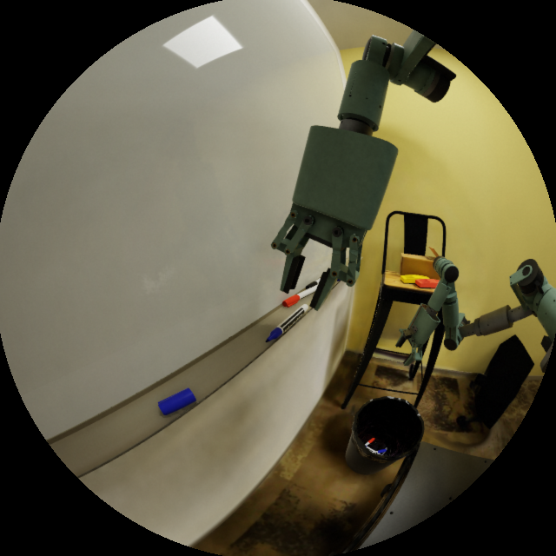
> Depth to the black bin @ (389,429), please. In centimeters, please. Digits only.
59.7
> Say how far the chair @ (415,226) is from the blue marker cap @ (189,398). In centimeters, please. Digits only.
113.7
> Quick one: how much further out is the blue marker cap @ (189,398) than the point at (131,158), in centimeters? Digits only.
3.1
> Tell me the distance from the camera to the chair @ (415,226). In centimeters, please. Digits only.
83.6
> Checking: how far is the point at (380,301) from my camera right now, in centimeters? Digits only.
73.1
